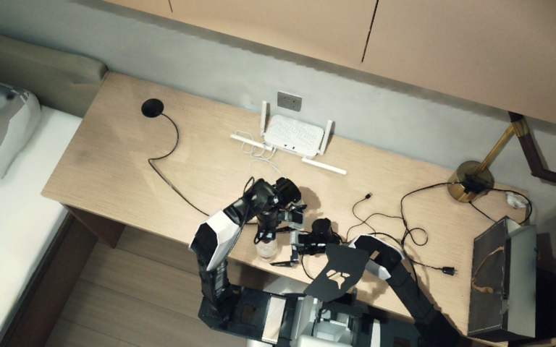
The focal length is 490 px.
How far back from the lens is the spot at (308, 69)?
~152 cm
Tell me the distance between the camera and the gift bag at (503, 270).
~138 cm
How far is the white router at (302, 139) to the dark wall socket plate at (289, 100)?
~16 cm
If I drew a straight line from the spot at (242, 285) to the gift bag at (503, 270), how long would it be?
~128 cm
